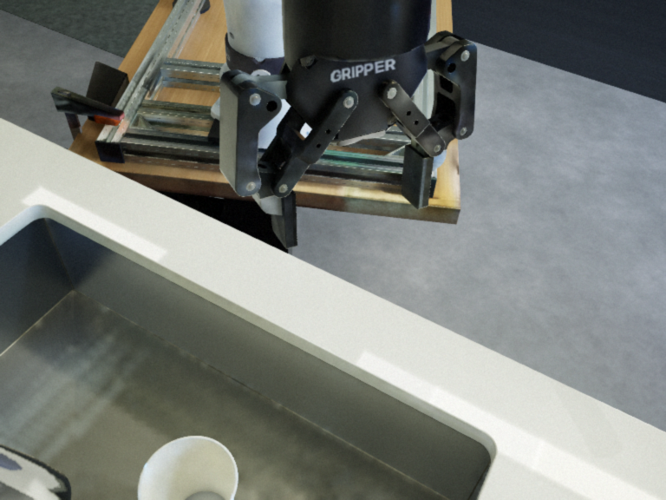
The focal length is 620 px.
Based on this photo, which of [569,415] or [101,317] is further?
[101,317]

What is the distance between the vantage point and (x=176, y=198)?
1.06 metres

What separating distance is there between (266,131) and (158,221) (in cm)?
27.2

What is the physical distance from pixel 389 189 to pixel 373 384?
410mm

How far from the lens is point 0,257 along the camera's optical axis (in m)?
0.69

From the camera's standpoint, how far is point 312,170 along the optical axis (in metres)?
0.92

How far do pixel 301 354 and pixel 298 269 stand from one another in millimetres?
90

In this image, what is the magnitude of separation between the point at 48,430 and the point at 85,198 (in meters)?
0.27

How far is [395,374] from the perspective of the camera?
1.892 feet

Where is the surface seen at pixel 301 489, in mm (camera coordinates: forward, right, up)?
(668, -34, -256)

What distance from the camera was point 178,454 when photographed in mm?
595

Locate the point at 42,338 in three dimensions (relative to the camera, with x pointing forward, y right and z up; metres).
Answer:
(0.776, -0.362, -0.110)

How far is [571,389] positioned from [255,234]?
618 millimetres

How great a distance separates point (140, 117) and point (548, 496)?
0.78 metres

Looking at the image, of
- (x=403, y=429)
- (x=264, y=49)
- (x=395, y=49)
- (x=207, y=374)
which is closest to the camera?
(x=395, y=49)

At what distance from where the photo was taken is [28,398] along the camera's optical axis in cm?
72.3

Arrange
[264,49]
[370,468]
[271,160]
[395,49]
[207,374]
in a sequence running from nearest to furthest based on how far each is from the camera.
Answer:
[395,49]
[271,160]
[370,468]
[207,374]
[264,49]

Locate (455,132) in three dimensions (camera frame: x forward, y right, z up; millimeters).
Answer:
(369, 73, 70)

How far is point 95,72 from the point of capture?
1.05 meters

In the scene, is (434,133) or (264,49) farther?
(264,49)

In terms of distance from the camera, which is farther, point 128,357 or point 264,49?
point 264,49

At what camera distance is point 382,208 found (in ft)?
3.06

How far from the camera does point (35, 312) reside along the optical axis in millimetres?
780
